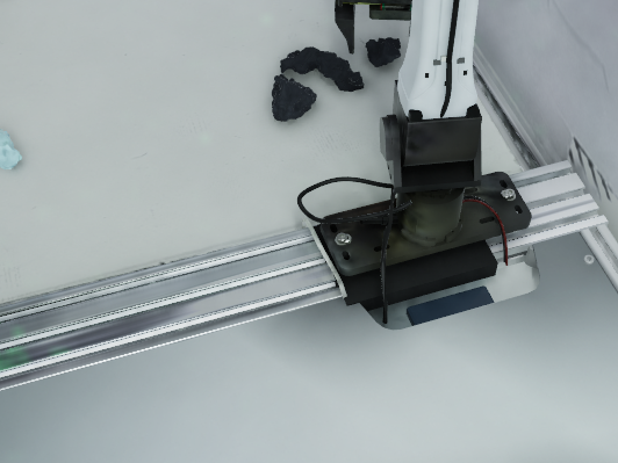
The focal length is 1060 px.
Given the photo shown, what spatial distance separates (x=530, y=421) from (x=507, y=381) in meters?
0.043

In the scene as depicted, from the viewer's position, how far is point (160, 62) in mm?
1225

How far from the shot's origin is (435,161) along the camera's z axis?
3.149 ft

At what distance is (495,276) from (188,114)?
38.2 cm

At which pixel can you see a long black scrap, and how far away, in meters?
(304, 64), 1.198 meters

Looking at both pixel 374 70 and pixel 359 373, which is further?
pixel 374 70

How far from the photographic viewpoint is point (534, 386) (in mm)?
944

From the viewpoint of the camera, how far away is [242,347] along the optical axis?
3.179 feet

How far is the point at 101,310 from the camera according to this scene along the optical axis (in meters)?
0.994

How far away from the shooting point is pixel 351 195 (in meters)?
1.099

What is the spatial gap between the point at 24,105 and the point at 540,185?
1.870 ft

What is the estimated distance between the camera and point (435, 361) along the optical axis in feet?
3.151

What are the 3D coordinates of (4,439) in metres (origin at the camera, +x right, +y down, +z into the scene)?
(-0.259, 0.177, 0.911)

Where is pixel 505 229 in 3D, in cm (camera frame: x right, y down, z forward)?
(19.2, -0.2, 103.1)

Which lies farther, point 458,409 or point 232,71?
point 232,71

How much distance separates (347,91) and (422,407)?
414 millimetres

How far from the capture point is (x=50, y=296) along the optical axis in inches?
39.50

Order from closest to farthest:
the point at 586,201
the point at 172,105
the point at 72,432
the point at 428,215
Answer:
1. the point at 72,432
2. the point at 428,215
3. the point at 586,201
4. the point at 172,105
